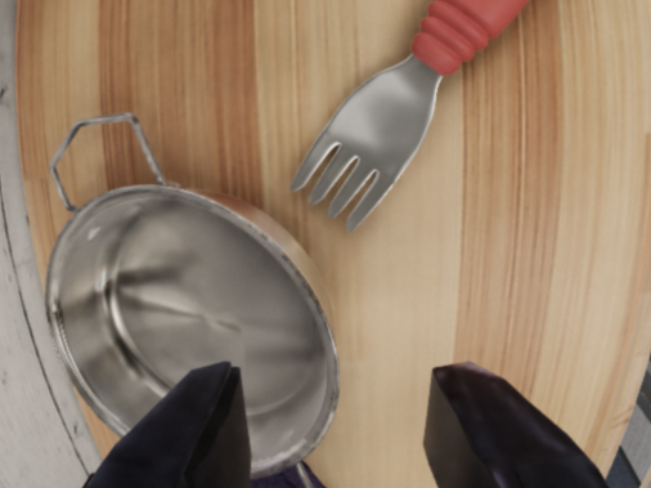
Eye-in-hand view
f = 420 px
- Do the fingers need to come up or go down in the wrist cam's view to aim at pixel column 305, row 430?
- down
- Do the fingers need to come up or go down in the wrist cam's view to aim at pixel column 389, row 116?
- up
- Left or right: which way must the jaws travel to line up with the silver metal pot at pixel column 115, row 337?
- left
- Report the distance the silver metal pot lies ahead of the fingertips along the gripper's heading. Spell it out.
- six centimetres
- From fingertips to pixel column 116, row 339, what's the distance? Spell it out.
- eleven centimetres
